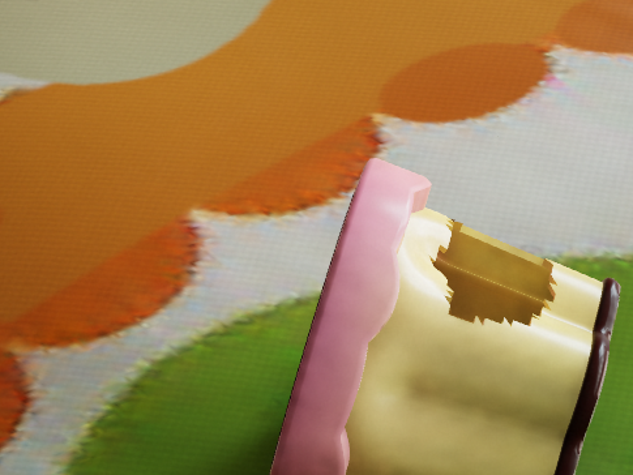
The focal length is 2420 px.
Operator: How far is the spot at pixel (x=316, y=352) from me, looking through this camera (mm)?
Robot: Around 342 millimetres
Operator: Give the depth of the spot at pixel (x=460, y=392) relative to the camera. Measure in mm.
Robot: Around 350 millimetres
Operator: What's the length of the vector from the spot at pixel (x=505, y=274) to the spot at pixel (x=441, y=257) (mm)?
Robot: Around 10 millimetres
